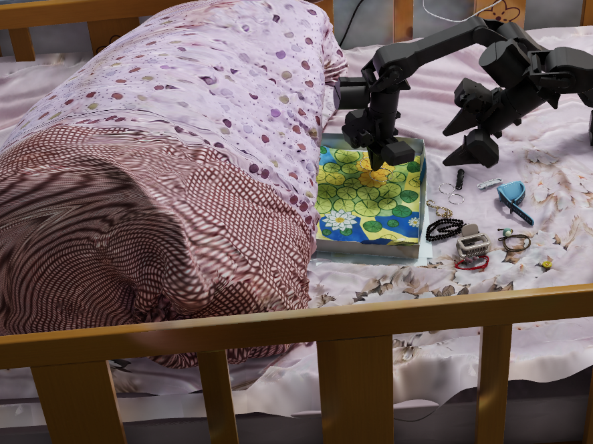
What depth would a depth sensor at the camera report for the black bead necklace seen at (x=460, y=224)? I need it in m. Leave out the unit.
2.35

From where this photo was taken, how far away is the blue smart watch seen at (x=518, y=187)? I need it in m. Leave out the unit.
2.41

I want to know how far the surface at (x=515, y=167) is from the camera. I need it in m. Leave out the unit.
2.50

How long would a straight line from the blue smart watch seen at (x=518, y=187) to the surface at (x=181, y=175) be? I need it in m. Leave out the unit.
0.80

Distance of the surface at (x=212, y=99) from the lens? I need it in m. Leave out the unit.
2.20

